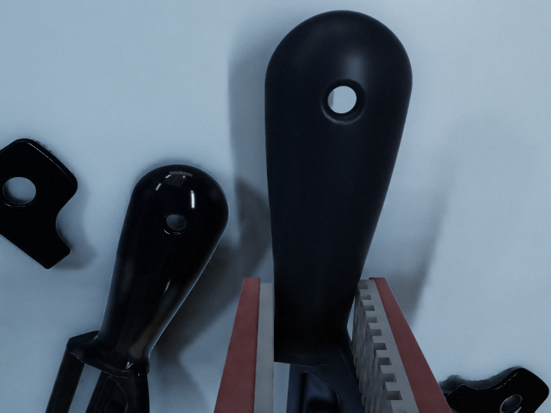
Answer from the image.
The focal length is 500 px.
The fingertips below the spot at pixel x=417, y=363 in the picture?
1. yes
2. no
2.

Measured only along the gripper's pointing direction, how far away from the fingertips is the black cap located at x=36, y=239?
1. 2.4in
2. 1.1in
2.

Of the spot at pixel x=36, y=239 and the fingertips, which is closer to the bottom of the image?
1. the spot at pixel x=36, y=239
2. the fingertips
2.

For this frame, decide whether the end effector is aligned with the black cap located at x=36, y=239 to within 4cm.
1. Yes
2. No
2.

